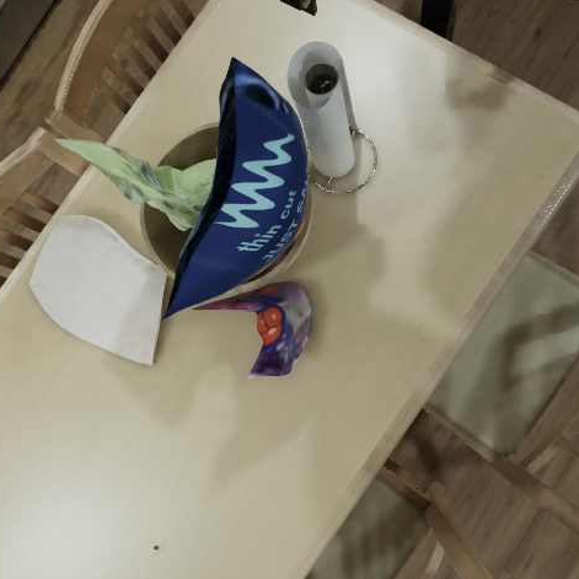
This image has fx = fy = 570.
What distance separates the blue potato chips bag at (x=251, y=204) from the camera?

Maybe 67.5 cm.

Which is more close to camera, the green snack bag at (x=167, y=185) or the white paper towel roll at (x=333, y=123)?

Should be the white paper towel roll.

How far does point (x=63, y=289) lie from the point of view of this shot?

103.4 cm or so.

In this photo, does the wooden chair at (x=126, y=10) lie less than 150 cm from the point the shot was taken from?

Yes.

What's the depth of the white napkin at (x=102, y=290) in this frame?

Depth: 101.7 cm.

The wooden chair at (x=126, y=10) is how far from the white paper towel roll at (x=333, y=123)?

Best guess: 51.7 cm.

